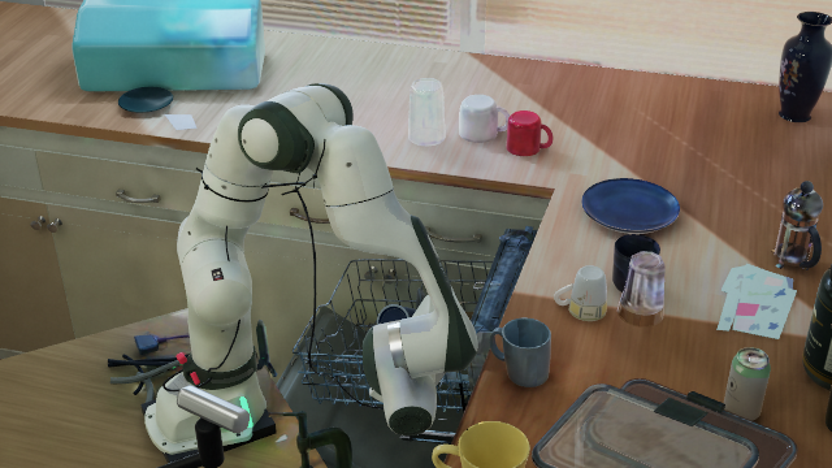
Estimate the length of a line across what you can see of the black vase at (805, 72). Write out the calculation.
Actual span ~ 26.7 cm
Opposite edges: (805, 12), (805, 121)
Span in pixels = 121 - 12 = 109 px
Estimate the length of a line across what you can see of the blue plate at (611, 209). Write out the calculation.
Actual span ~ 20.8 cm
Opposite edges: (582, 206), (679, 206)
Span in pixels = 679 - 582 = 97 px
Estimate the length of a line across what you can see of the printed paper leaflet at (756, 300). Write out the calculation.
Actual span ~ 12.2 cm
Opposite edges: (726, 296), (791, 306)
Span in pixels = sqrt((791 - 726)**2 + (306 - 296)**2) = 66 px
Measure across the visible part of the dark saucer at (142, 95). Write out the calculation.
Actual span ~ 13.5 cm
Opposite edges: (118, 100), (172, 100)
Span in pixels = 172 - 118 = 54 px
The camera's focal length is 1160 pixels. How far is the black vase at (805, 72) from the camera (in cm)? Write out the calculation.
Distance from the camera = focal length * actual span / span in pixels = 1160 * 26.7 / 109 = 284.1 cm
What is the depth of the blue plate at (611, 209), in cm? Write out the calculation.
Distance from the camera = focal length * actual span / span in pixels = 1160 * 20.8 / 97 = 248.7 cm
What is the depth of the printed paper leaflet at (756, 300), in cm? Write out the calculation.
Distance from the camera = focal length * actual span / span in pixels = 1160 * 12.2 / 66 = 214.4 cm
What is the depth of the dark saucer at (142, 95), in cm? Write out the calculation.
Distance from the camera = focal length * actual span / span in pixels = 1160 * 13.5 / 54 = 290.0 cm
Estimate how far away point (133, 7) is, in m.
2.946
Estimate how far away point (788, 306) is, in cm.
222.0
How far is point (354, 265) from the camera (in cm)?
286.9
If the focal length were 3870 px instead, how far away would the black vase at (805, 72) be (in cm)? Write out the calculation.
Distance from the camera = focal length * actual span / span in pixels = 3870 * 26.7 / 109 = 948.0 cm
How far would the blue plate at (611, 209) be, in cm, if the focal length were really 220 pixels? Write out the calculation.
Distance from the camera = focal length * actual span / span in pixels = 220 * 20.8 / 97 = 47.2 cm
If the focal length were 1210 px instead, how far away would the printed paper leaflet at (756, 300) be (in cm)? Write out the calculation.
Distance from the camera = focal length * actual span / span in pixels = 1210 * 12.2 / 66 = 223.7 cm
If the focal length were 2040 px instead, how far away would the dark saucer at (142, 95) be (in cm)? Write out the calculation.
Distance from the camera = focal length * actual span / span in pixels = 2040 * 13.5 / 54 = 510.0 cm
